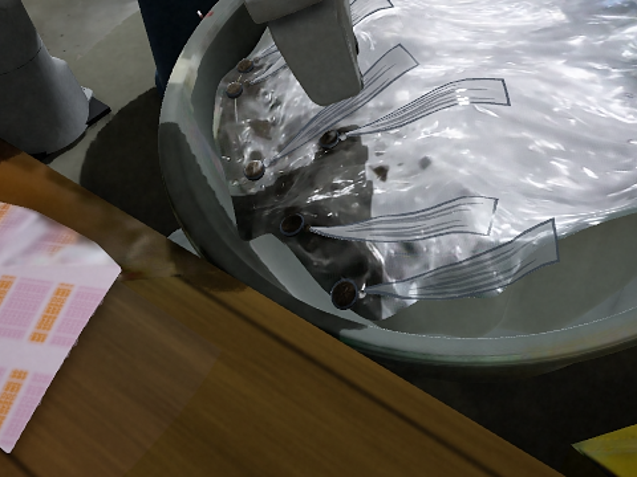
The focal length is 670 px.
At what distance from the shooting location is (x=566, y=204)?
1.748ft

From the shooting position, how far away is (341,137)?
0.647 metres

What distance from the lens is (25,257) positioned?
1.488 ft

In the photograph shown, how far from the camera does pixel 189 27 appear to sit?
92.6cm

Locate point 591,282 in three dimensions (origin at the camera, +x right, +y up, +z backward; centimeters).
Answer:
(23.0, -3.8, -55.8)

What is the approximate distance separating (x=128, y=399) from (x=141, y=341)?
38 millimetres

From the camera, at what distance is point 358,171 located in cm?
61.4

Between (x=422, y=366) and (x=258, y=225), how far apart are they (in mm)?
214

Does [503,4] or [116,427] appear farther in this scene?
[503,4]

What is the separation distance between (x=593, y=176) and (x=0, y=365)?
0.462 m

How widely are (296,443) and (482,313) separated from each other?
9.44 inches

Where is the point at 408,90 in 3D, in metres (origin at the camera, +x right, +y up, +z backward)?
(0.088, 0.145, -0.653)

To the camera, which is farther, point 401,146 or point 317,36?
point 401,146

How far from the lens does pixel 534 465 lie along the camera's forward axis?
335 mm

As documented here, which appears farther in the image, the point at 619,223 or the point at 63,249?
the point at 619,223

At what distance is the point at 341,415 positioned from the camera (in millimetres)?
365

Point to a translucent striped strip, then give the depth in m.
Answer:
(478, 274), 0.514 m

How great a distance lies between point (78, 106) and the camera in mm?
1054
